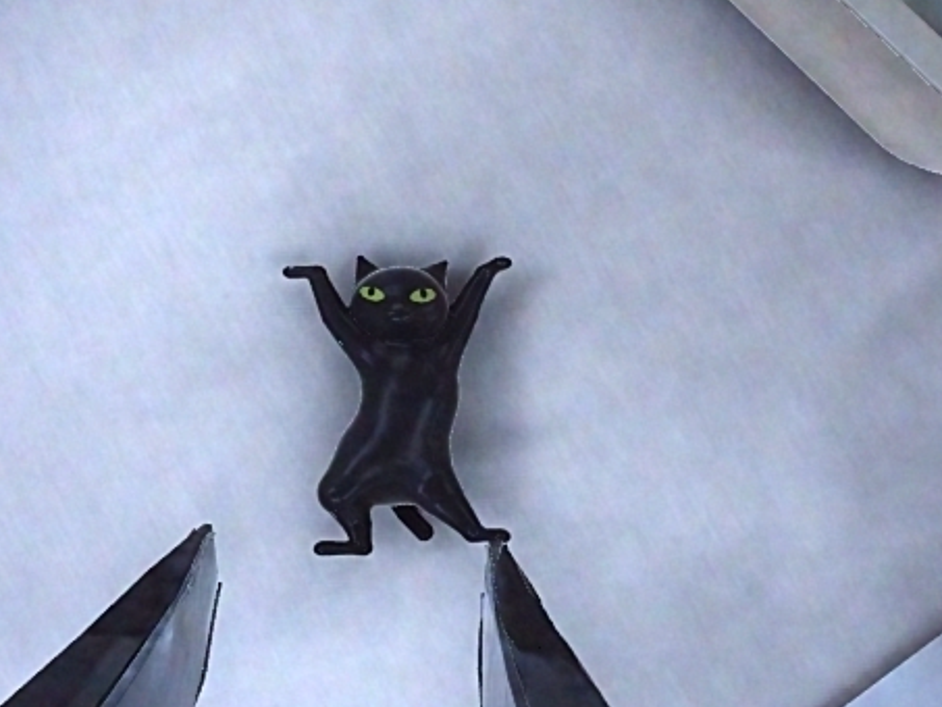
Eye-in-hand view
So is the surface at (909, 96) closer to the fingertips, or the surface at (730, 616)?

the surface at (730, 616)

